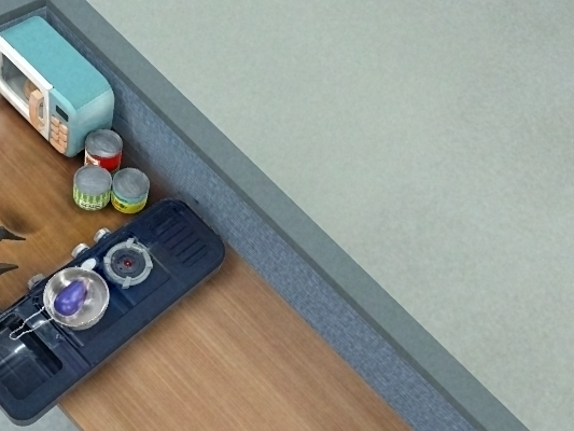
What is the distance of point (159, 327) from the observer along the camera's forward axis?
1.15 m

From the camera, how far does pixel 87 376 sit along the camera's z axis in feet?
3.48

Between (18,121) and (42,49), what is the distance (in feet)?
0.54

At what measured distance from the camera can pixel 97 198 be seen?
1188 millimetres

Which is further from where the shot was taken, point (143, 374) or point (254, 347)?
point (254, 347)

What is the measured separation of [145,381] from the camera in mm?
1099

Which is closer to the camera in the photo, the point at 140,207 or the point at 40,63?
the point at 40,63

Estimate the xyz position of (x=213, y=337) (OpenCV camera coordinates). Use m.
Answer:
(-0.123, 0.206, 1.166)

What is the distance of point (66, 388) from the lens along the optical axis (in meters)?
1.02

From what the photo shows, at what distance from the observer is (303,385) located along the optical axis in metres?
1.17

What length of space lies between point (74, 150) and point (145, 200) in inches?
5.97

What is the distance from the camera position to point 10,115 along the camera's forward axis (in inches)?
49.87

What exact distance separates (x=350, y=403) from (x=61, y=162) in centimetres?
66.6

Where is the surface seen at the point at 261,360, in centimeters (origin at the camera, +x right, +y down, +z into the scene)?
(-4.4, 24.5, 116.9)

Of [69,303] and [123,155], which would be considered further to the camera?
[123,155]

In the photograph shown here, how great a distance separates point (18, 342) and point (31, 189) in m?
0.28

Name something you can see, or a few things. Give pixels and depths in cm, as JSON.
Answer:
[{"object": "purple toy eggplant", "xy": [74, 294], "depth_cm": 104.0}]

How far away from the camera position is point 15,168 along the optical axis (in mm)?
1218
